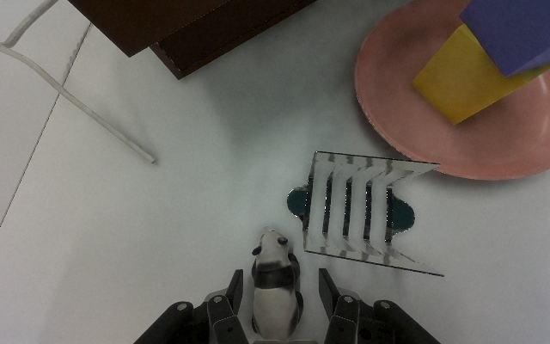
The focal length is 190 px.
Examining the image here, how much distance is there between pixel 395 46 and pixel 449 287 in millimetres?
244

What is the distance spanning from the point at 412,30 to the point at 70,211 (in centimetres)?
44.2

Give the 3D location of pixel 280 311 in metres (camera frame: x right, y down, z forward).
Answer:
(0.004, 0.101, 0.134)

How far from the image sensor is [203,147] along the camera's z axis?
215 mm

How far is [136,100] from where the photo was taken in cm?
24.2

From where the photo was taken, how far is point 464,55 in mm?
143

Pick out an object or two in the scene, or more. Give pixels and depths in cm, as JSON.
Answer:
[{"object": "silver metal rack", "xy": [405, 213], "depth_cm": 17.0}, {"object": "cord", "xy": [19, 33], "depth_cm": 22.0}, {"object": "panda figurine", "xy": [271, 248], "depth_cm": 14.8}, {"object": "yellow cube", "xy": [461, 92], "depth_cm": 15.9}]

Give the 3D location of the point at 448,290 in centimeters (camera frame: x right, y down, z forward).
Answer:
(14.7, 10.0, 15.7)

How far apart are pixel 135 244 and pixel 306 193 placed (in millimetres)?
190

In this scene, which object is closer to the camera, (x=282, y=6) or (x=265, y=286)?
(x=265, y=286)

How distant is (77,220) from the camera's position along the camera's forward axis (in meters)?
0.21

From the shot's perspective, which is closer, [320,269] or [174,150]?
[320,269]

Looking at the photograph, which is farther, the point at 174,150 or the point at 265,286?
the point at 174,150

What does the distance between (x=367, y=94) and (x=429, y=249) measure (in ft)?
0.52

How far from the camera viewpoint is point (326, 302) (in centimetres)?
13.2

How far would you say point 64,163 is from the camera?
232 millimetres

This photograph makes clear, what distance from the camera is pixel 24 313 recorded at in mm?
196

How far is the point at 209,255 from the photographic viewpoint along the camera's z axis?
0.19 metres
